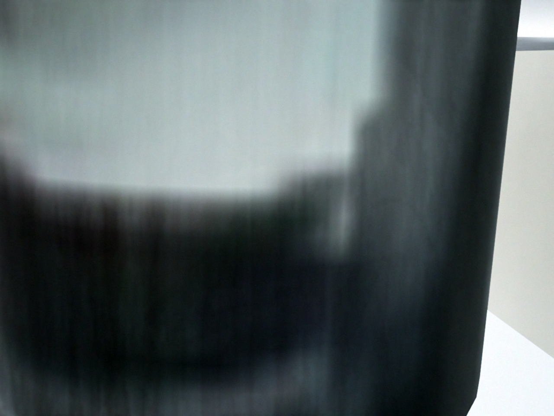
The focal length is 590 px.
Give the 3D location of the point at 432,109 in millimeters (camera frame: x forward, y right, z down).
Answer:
(73, 19, -12)

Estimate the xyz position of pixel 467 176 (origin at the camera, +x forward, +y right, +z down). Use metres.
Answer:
(0.080, 0.026, -0.004)

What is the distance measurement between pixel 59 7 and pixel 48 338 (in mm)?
42

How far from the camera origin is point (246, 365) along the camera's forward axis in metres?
0.073

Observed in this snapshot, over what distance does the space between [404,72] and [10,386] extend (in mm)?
71

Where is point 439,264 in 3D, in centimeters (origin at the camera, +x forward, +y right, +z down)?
(8.0, 2.2, 0.8)

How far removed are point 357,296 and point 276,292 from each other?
0.035 ft

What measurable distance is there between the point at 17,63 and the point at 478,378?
0.086 m

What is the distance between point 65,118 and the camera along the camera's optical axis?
0.225 feet

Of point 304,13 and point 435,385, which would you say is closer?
point 304,13

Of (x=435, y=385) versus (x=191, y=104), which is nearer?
(x=191, y=104)

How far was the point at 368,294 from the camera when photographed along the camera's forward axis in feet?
0.244

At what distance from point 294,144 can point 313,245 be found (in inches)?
0.49

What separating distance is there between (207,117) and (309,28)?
1.5 cm

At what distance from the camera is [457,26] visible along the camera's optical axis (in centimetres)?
7.2

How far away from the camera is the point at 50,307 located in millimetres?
76

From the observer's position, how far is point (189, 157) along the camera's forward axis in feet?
0.217

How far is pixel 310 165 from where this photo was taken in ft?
0.222

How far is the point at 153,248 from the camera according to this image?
2.73 inches

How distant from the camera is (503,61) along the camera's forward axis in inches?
3.26
